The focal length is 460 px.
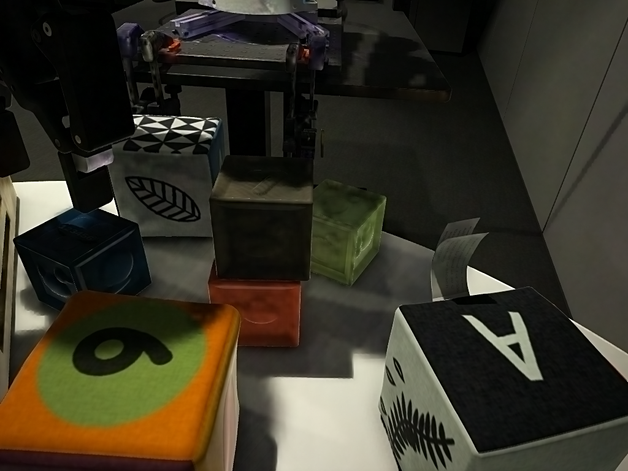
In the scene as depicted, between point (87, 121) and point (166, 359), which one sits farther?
point (87, 121)

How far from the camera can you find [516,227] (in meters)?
1.815

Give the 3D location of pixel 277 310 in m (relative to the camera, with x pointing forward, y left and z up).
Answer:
(0.279, 0.022, -0.045)

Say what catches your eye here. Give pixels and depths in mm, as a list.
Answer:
- dark cube (270,225): 246 mm

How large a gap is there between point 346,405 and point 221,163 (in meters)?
0.229

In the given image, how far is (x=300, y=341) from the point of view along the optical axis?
0.980 ft

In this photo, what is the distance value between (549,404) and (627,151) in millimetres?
1305

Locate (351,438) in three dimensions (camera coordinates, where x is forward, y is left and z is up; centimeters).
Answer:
(24.5, -2.0, -10.8)

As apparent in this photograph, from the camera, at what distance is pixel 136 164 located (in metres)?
0.341

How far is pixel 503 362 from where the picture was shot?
18.8cm

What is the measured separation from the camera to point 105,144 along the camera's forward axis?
21.9cm

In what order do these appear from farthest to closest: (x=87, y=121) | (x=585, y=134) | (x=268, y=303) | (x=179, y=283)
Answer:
1. (x=585, y=134)
2. (x=179, y=283)
3. (x=268, y=303)
4. (x=87, y=121)

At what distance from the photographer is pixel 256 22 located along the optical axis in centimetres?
83.1

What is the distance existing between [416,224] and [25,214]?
5.056 ft

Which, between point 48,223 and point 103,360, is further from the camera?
point 48,223

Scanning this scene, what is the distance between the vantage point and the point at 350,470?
230mm

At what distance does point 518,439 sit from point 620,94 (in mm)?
1467

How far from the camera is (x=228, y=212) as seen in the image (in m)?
0.242
